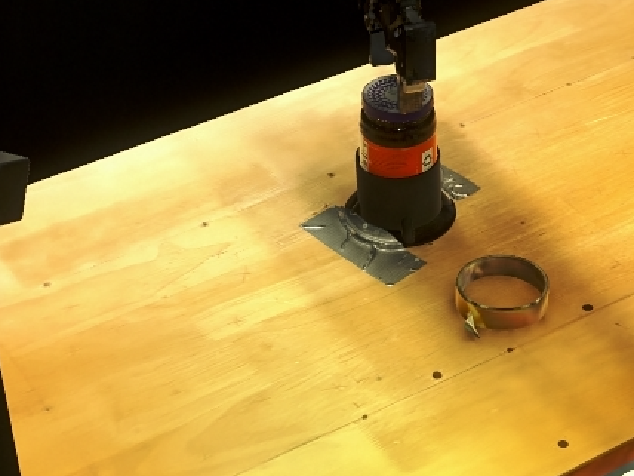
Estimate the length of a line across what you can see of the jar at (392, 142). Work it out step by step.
Real size ~ 7.0 cm
Edges: (360, 142), (436, 142)
Size in the image = 436 - 360 = 76 px
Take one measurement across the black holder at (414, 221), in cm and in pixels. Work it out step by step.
Real size ~ 9.5 cm
Edges: (349, 197), (447, 196)
Size in the image = sqrt((447 - 349)**2 + (197 - 196)**2) = 98 px
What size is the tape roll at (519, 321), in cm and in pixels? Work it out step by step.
Real size ~ 8.4 cm
Edges: (456, 302), (549, 281)
Size in the image = sqrt((549 - 456)**2 + (302 - 281)**2) = 95 px
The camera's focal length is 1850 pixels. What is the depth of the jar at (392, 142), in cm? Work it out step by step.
Distance from the camera = focal length * real size / size in the image = 1850 * 7.0 / 76 = 170.4 cm
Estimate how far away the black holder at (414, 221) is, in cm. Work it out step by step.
Distance from the camera = focal length * real size / size in the image = 1850 * 9.5 / 98 = 179.3 cm
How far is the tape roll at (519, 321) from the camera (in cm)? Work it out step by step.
Distance from the camera = focal length * real size / size in the image = 1850 * 8.4 / 95 = 163.6 cm
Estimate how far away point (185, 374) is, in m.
1.562
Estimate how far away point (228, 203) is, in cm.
175.3
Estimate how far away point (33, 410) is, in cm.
152.5
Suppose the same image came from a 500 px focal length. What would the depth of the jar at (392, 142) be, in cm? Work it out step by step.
Distance from the camera = focal length * real size / size in the image = 500 * 7.0 / 76 = 46.1 cm
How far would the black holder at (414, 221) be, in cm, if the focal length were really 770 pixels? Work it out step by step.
Distance from the camera = focal length * real size / size in the image = 770 * 9.5 / 98 = 74.6 cm
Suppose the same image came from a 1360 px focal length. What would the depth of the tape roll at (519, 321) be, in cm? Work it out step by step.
Distance from the camera = focal length * real size / size in the image = 1360 * 8.4 / 95 = 120.3 cm
